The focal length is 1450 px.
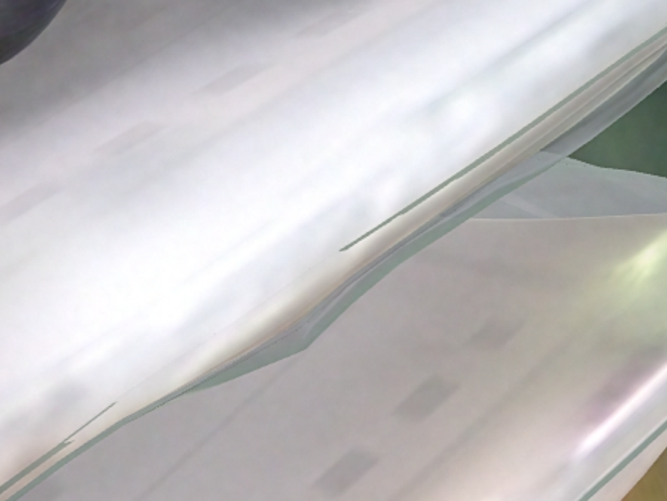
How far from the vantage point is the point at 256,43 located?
27.1cm

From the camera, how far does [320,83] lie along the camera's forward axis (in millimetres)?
231

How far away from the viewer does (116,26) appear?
0.34 m

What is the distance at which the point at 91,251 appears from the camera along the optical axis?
21.3 centimetres

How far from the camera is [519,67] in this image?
0.23m

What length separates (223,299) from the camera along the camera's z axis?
20.8cm

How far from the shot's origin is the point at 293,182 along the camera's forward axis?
21.3cm

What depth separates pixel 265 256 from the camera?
0.21 m

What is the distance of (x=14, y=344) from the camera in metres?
0.20
